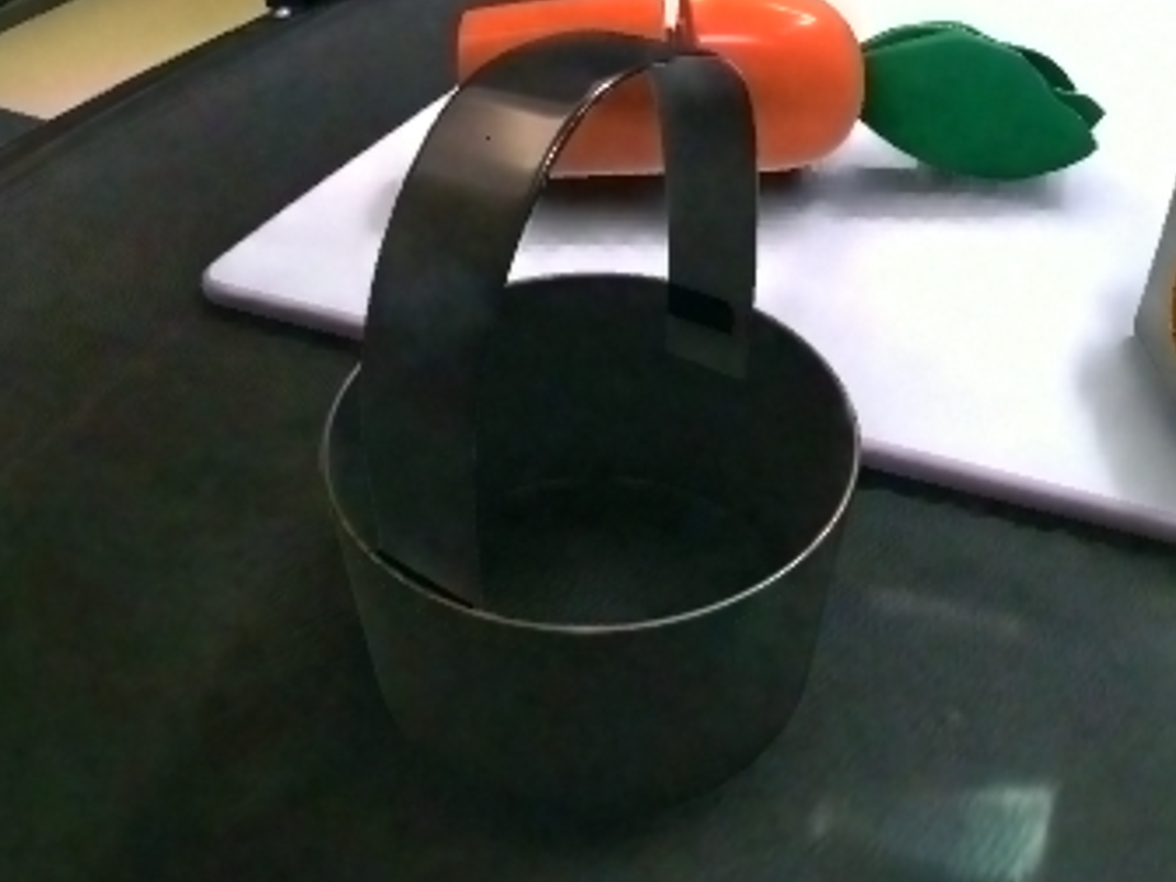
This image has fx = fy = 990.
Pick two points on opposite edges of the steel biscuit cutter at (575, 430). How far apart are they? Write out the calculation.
True size ≈ 5.7 cm
Edge pixels: (329, 501), (825, 359)
Apparent size = √((825 - 329)² + (501 - 359)²) = 516 px
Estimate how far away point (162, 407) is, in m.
0.16
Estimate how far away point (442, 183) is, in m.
0.07
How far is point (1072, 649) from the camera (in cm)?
11.3
